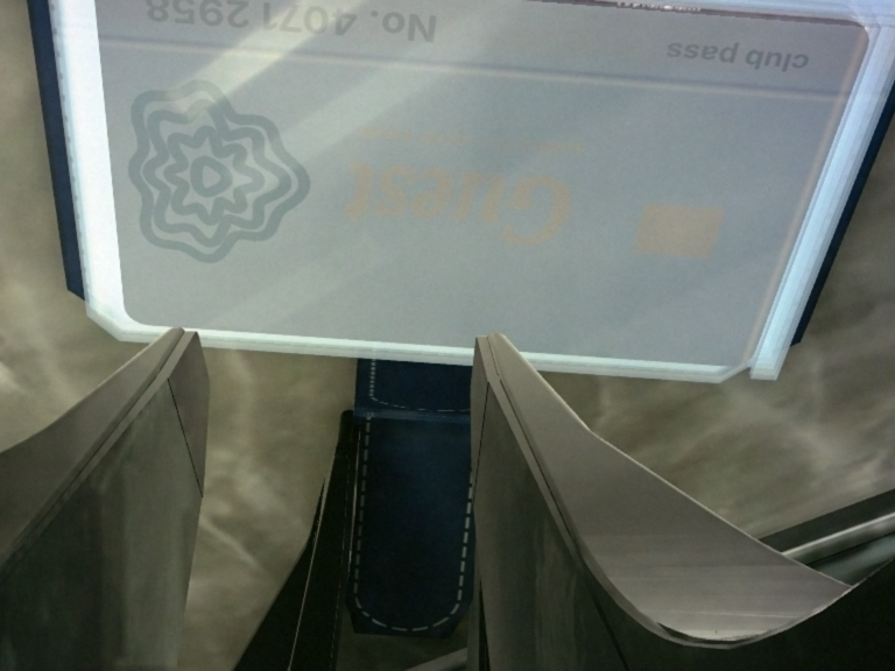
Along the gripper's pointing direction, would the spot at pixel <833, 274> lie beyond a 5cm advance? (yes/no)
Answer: No
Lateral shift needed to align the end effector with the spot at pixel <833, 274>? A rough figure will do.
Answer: 7cm to the right
